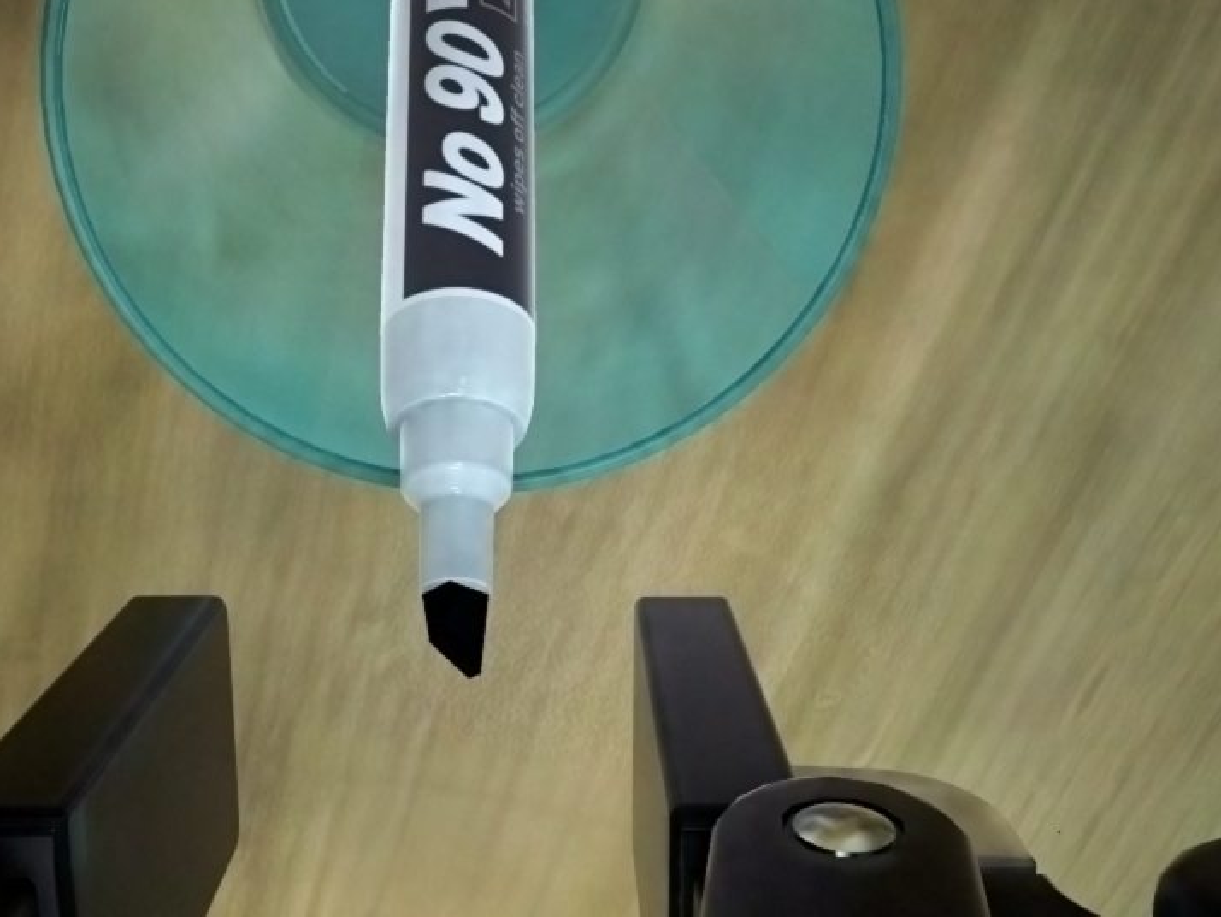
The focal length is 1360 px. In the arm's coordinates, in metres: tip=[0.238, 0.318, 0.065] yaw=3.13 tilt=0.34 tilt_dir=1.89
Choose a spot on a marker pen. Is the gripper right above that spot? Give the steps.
Marker pen: at (442, 202)
Spot straight below the gripper: (426, 549)
Gap right in the picture ≈ 0.004 m
Gap up in the picture ≈ 0.023 m
Picture right, in the arm's axes = (cos(yaw), sin(yaw)) = (cos(3.13), sin(3.13)) = (-1.000, 0.012)
Picture up, in the arm's axes = (-sin(yaw), cos(yaw)) = (-0.012, -1.000)
Move = gap right · picture right + gap up · picture up = 0.004 · (-1.000, 0.012) + 0.023 · (-0.012, -1.000) = (-0.004, -0.023) m
Goal = tip + move = (0.238, 0.318) + (-0.004, -0.023) = (0.234, 0.295) m
Length of the move = √((-0.004)² + (-0.023)²) = 0.023 m
Lined up (within 0.02 m)? 0.023 ≥ 0.02, so no
